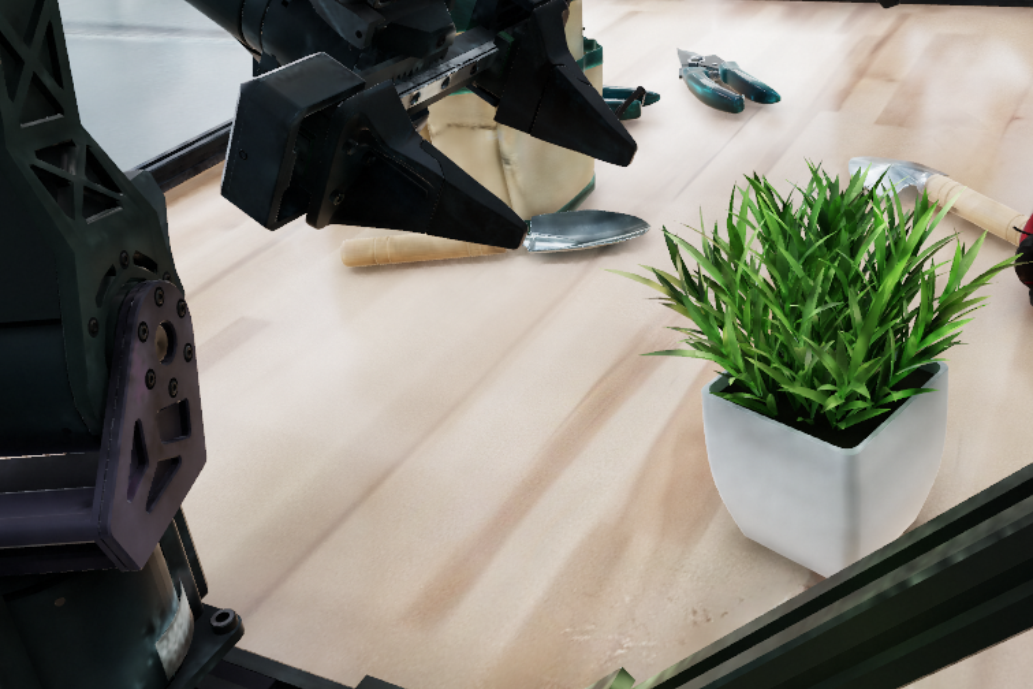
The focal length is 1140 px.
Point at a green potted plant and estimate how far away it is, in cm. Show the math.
Pixel: (775, 424)
Edge pixels: (762, 182), (933, 483)
Size in pixels = √((933 - 762)² + (483 - 182)²) = 346 px
True size ≈ 12.6 cm
Depth = focal length · true size / size in pixels = 1140 · 12.6 / 346 = 41.5 cm
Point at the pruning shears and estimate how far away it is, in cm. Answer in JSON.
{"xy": [722, 99], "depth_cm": 83.4}
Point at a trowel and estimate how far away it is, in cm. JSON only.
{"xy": [566, 235], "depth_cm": 67.5}
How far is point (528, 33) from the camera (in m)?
0.496
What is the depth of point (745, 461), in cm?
40.2
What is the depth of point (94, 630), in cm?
31.0
